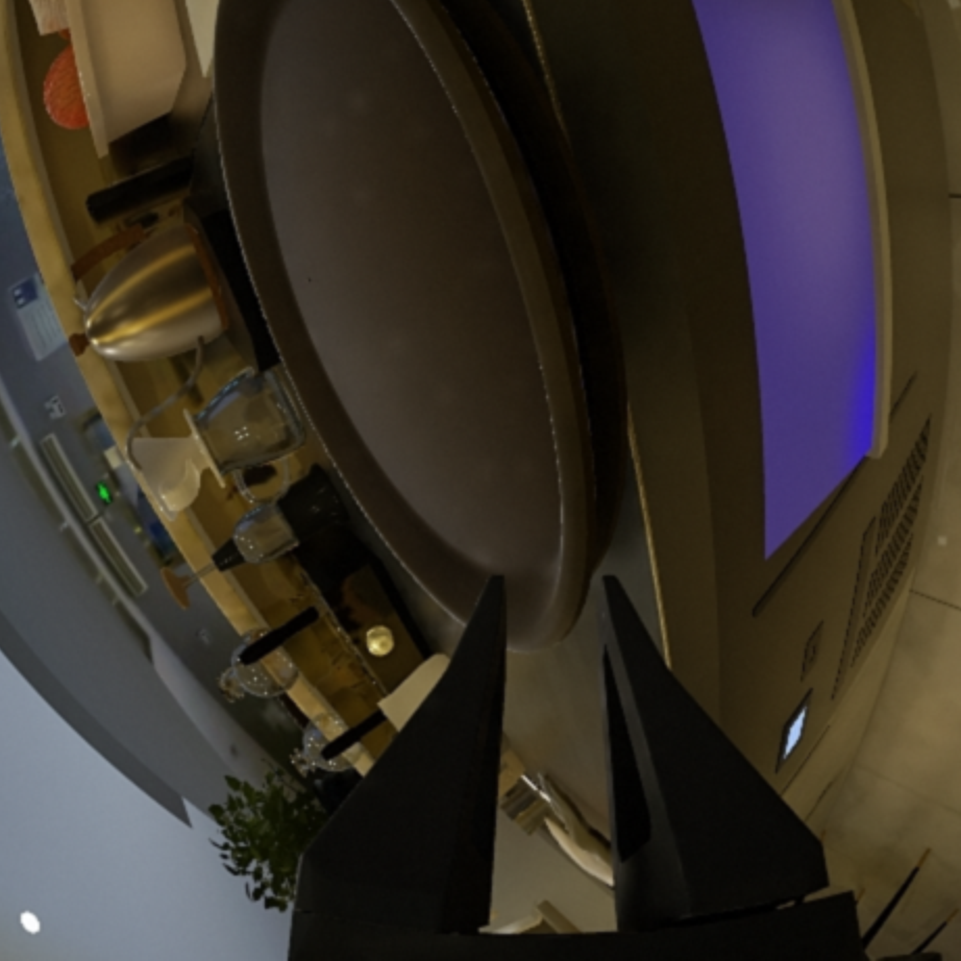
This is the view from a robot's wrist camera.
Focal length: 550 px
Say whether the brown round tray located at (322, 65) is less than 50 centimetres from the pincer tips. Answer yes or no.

yes

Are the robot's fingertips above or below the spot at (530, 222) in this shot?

below

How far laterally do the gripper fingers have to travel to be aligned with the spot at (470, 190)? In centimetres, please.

2.1 centimetres to the left

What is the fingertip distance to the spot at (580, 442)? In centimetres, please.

about 3.7 centimetres

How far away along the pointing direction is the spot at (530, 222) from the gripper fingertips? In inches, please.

about 0.8 inches

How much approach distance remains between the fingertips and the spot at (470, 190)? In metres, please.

about 0.072 metres

